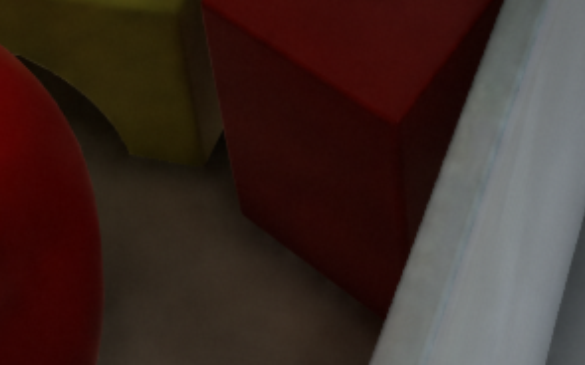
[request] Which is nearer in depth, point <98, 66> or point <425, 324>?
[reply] point <425, 324>
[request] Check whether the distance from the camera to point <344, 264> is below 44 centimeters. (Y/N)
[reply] Y
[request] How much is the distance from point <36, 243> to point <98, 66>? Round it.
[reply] 5 centimeters
